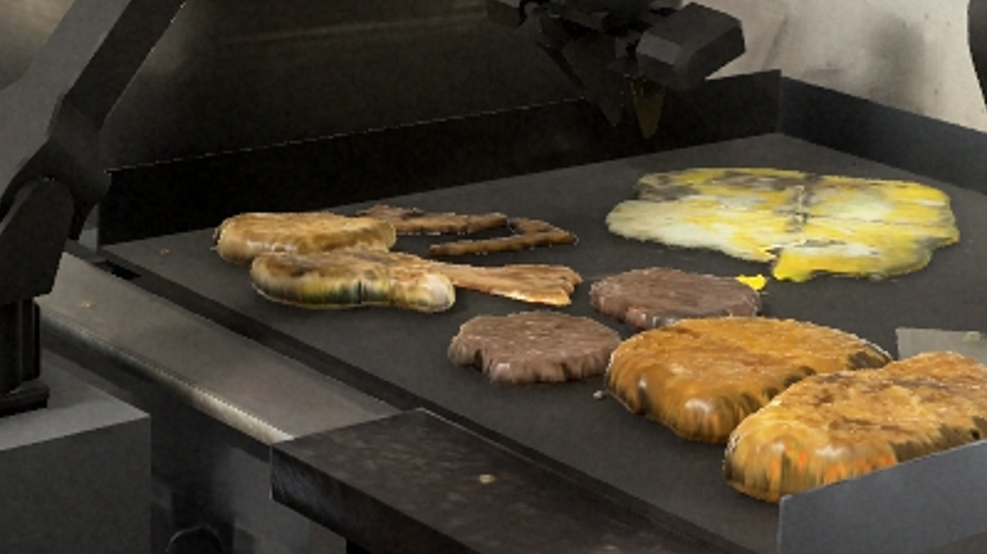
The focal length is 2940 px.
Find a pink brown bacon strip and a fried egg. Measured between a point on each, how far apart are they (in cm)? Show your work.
Pink brown bacon strip: pixel (545, 290), depth ≈ 175.0 cm
Fried egg: pixel (716, 181), depth ≈ 201.5 cm
Gap in the image plane ≈ 13.7 cm
Depth gap = 201.5 - 175.0 = 26.5 cm
Distance = √(gap in the image plane² + depth gap²) = √(13.7² + 26.5²) = 29.8 cm
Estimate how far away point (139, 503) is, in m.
1.554
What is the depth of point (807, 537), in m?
1.359
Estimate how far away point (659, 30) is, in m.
1.826
